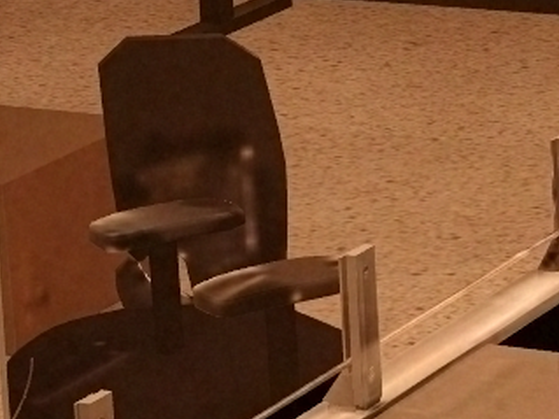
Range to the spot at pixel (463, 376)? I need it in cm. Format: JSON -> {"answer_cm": 386}
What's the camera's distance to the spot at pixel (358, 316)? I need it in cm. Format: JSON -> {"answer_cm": 372}
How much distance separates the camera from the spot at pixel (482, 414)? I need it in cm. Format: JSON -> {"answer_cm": 374}
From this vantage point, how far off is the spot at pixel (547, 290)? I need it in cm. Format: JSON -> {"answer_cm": 412}
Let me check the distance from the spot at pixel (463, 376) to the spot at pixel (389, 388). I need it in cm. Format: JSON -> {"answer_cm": 9}
